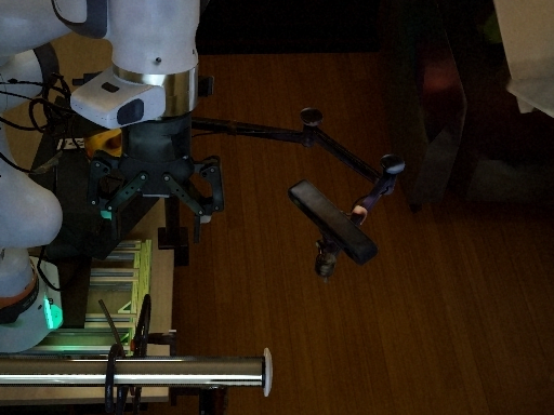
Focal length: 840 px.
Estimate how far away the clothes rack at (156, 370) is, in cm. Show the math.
True span: about 10.5 cm
Edges: (140, 386), (271, 380)
Apparent span = sqrt((271 - 140)^2 + (386 - 380)^2) = 131 px
Depth = focal length * true span / apparent span = 840 * 10.5 / 131 = 67.3 cm
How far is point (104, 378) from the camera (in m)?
0.66
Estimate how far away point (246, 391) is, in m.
2.48
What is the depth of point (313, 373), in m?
2.54
